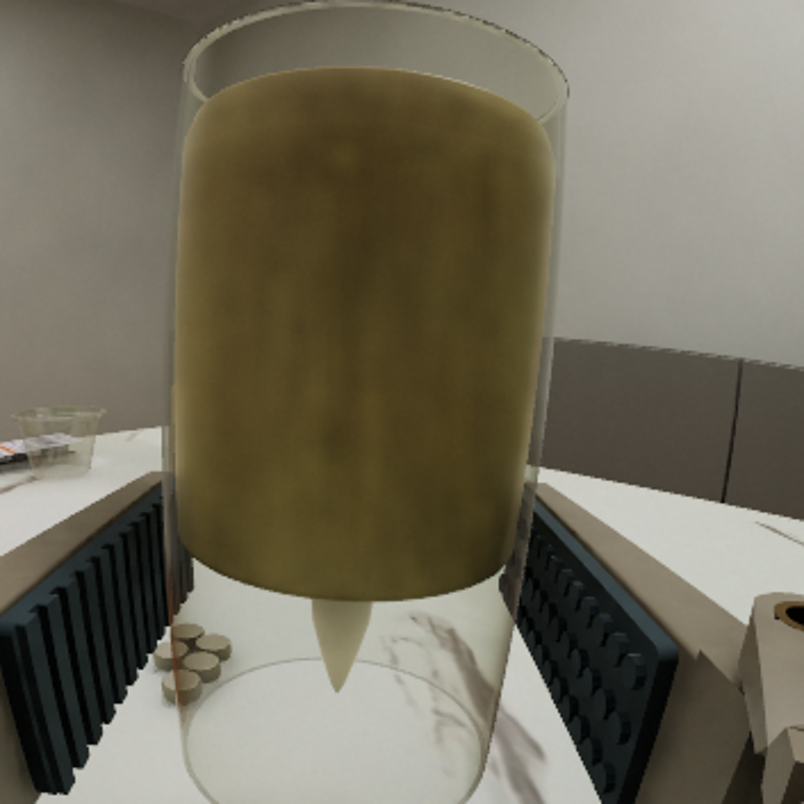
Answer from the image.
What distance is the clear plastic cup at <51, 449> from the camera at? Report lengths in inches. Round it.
The clear plastic cup at <51, 449> sits about 15 inches away.
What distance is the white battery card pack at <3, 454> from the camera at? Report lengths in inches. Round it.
The white battery card pack at <3, 454> sits about 16 inches away.
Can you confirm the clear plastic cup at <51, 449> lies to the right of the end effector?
No.
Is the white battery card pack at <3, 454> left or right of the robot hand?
That's left.
